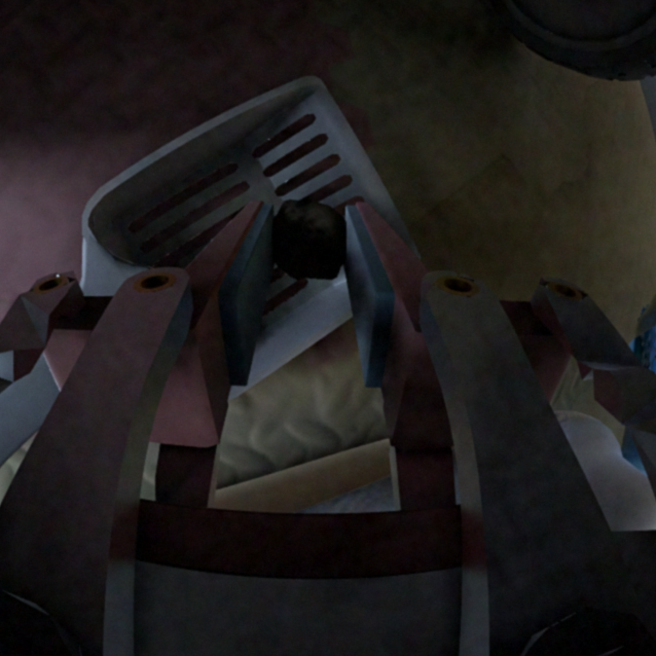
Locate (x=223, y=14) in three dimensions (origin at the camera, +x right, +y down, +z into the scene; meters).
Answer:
(-0.046, -0.141, 0.118)

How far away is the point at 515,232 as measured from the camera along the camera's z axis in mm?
201

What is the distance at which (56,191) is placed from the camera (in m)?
0.106

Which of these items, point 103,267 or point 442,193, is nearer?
point 103,267

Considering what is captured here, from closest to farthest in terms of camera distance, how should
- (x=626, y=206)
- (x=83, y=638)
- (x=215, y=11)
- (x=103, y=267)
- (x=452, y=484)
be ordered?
(x=83, y=638) < (x=452, y=484) < (x=103, y=267) < (x=215, y=11) < (x=626, y=206)

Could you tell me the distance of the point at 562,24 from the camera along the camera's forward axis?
0.139m

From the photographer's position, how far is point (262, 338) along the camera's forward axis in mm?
142

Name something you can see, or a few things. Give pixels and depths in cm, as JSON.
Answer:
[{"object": "grey litter scoop", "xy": [102, 249], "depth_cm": 9.4}]

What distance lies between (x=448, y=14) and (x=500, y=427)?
25.8 cm

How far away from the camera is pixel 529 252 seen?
208 millimetres

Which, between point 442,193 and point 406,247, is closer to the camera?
point 406,247

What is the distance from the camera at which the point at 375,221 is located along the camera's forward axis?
87 millimetres

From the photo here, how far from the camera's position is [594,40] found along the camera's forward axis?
0.129 meters

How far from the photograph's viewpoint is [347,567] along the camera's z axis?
0.021 m

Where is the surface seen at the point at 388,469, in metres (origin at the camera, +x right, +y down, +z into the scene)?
(0.020, 0.046, 0.114)

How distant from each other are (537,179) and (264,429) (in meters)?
0.228

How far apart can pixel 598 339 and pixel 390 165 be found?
0.146 metres

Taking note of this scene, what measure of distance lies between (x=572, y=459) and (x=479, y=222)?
19.1 cm
